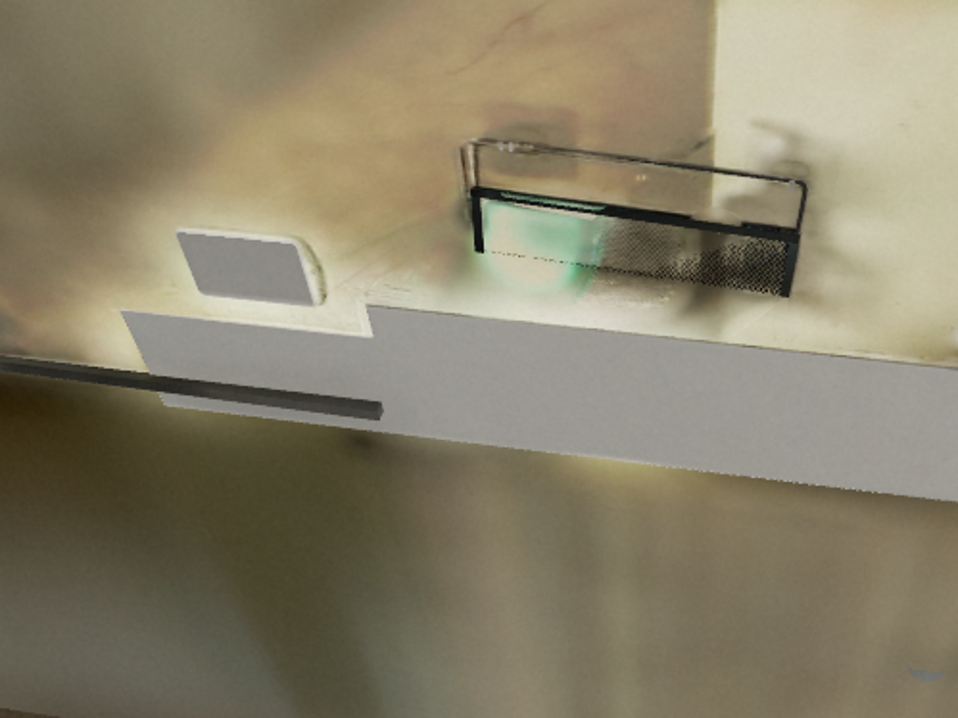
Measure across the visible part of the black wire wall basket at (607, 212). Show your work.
Actual size: about 25.9 cm
Edges: (470, 192), (800, 239)
Apparent size = sqrt((800 - 470)^2 + (239 - 192)^2) = 333 px
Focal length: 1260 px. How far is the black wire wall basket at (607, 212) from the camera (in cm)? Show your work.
Depth = focal length * actual size / apparent size = 1260 * 25.9 / 333 = 98.0 cm
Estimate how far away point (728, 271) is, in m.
1.005
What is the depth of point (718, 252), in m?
0.992
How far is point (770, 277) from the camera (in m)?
1.002
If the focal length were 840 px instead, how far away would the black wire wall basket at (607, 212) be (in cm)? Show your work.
Depth = focal length * actual size / apparent size = 840 * 25.9 / 333 = 65.3 cm
